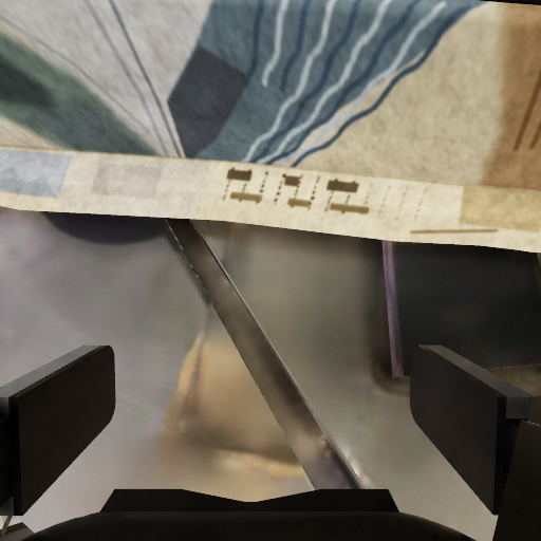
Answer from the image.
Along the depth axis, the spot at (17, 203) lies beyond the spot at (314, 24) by 63 millimeters.
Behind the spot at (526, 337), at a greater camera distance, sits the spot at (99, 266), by 35 millimeters.
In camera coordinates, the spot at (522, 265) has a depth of 169 millimeters.
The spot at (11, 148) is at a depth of 171 millimeters.
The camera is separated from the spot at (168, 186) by 162 millimeters.
